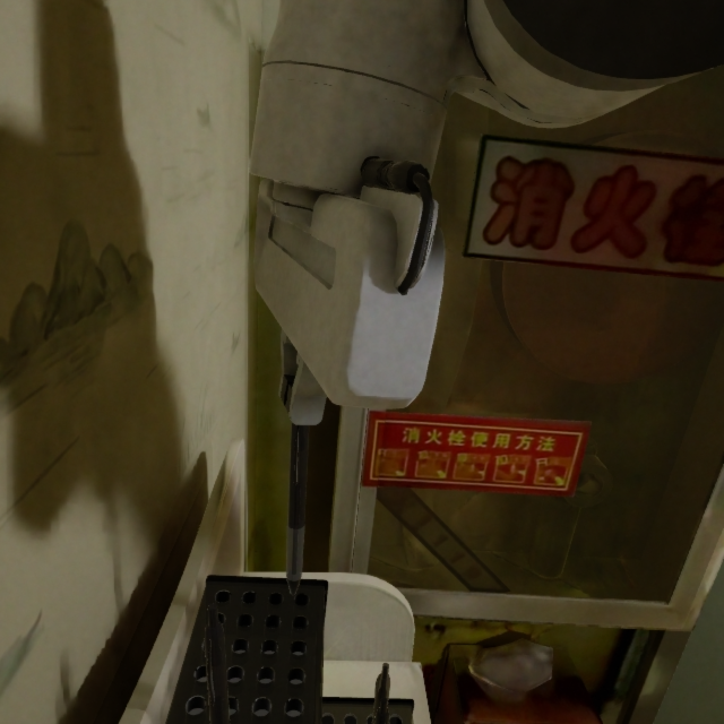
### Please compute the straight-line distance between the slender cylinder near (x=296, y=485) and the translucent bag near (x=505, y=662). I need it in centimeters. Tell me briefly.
Around 110.5 centimetres.

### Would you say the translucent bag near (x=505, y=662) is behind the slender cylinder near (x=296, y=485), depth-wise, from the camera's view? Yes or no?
yes

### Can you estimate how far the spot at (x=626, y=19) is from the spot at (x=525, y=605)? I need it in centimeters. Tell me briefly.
The distance is about 101.7 centimetres.

